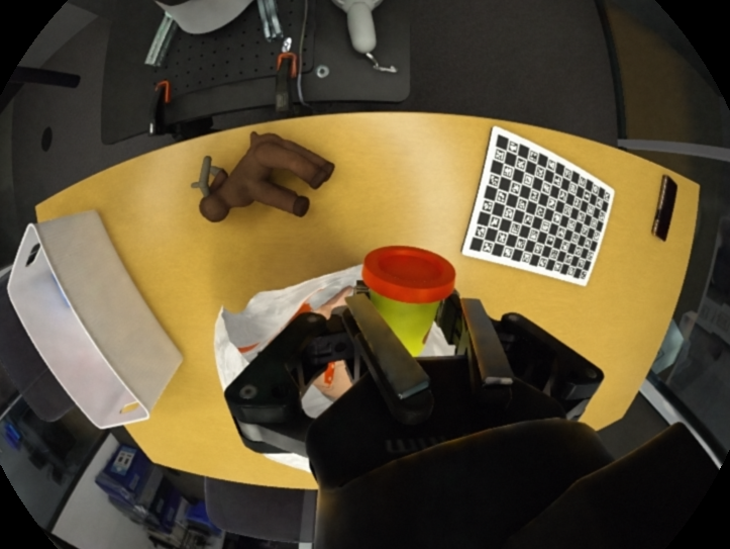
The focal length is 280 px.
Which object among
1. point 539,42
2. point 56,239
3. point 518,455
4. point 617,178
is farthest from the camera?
point 539,42

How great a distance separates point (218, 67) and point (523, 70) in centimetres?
159.6

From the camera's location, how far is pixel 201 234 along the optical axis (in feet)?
1.251

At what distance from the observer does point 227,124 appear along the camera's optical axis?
117.4 centimetres

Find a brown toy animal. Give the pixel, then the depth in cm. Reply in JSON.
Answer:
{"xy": [264, 147], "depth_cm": 29.5}

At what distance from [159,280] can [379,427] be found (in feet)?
1.645

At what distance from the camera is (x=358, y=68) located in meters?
0.344

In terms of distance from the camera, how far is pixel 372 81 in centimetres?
35.3

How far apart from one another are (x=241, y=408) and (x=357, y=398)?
34mm

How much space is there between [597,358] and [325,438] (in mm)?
784

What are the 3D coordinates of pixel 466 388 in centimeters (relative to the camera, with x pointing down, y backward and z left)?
(3.6, -8.1, -3.3)

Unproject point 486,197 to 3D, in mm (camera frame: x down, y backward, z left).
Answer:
(-113, -374, -178)

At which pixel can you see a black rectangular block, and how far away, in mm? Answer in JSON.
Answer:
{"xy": [659, 222], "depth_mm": 386}

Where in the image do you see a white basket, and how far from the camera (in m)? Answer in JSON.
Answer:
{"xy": [109, 327], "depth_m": 0.311}

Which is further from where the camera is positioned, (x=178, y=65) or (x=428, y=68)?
(x=428, y=68)

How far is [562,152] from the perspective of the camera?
0.355 metres

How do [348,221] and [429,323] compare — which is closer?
[429,323]

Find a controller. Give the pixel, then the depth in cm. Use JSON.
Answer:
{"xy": [360, 1], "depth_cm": 27.1}

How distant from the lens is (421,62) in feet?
3.626

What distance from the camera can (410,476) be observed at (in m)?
0.035

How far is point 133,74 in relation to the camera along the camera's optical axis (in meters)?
0.303
